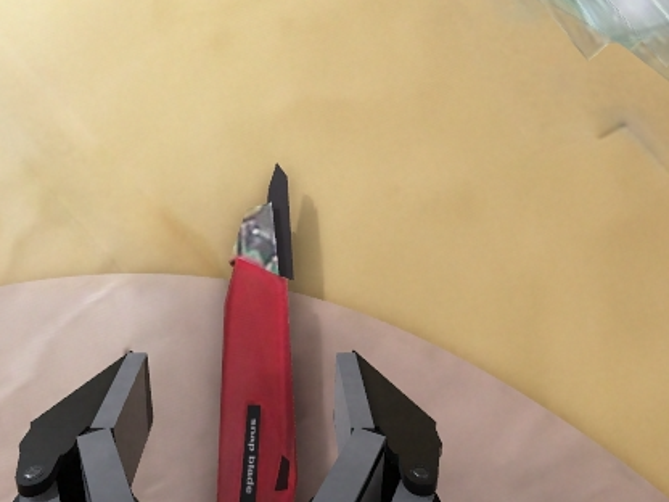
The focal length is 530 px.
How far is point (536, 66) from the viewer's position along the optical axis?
0.305 m

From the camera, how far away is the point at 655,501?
0.238 m

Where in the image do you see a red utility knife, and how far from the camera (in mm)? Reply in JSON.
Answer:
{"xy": [256, 362], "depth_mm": 224}

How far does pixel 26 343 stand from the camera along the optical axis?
0.228 metres

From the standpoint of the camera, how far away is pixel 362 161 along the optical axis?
0.910 ft

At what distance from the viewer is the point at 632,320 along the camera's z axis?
0.871ft

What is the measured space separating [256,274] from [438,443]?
0.123 meters

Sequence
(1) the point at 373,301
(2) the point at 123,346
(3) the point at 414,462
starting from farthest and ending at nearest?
(1) the point at 373,301
(2) the point at 123,346
(3) the point at 414,462

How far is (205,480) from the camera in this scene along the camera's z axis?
0.220m

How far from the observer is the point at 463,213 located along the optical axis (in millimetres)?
274

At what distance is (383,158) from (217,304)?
0.115 m

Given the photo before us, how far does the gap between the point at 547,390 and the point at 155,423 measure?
6.94 inches

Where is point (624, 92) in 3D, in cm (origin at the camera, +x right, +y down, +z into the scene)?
(15.7, -8.7, 30.5)

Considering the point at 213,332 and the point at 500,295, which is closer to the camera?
the point at 213,332

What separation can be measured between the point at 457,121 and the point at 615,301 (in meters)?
0.117

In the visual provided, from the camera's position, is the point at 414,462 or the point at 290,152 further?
the point at 290,152

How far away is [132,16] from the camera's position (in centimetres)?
29.2

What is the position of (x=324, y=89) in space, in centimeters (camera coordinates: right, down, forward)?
(-0.6, -8.9, 28.8)
